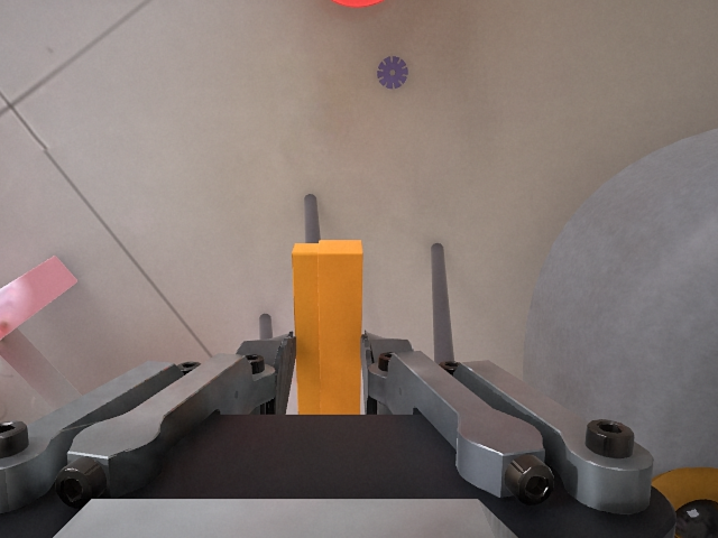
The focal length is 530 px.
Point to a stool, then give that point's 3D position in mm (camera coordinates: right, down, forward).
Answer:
[440, 297], at (76, 27, 495)

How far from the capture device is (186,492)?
68mm

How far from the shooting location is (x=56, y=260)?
1.994 ft

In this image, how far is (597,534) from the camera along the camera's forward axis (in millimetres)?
61

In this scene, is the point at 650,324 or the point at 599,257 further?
the point at 599,257

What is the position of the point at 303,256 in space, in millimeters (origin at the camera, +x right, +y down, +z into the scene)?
(-18, -4, 165)

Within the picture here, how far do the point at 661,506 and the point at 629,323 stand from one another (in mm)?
386

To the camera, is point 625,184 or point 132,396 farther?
point 625,184

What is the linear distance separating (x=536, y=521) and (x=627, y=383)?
1.316ft

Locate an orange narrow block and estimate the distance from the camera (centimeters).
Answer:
(319, 387), 18.4 centimeters

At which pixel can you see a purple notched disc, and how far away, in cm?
[392,79], 56.9 cm

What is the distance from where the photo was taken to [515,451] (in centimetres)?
6.7

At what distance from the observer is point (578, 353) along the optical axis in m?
0.46

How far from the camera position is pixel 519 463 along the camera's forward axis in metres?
0.07

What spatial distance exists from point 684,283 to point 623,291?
0.143 ft

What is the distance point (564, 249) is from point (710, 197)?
14.2cm

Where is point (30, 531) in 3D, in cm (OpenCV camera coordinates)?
(-3.8, 3.0, 5.9)

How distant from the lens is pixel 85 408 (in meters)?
0.08

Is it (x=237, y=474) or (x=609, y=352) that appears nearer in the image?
(x=237, y=474)

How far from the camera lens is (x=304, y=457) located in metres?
0.08
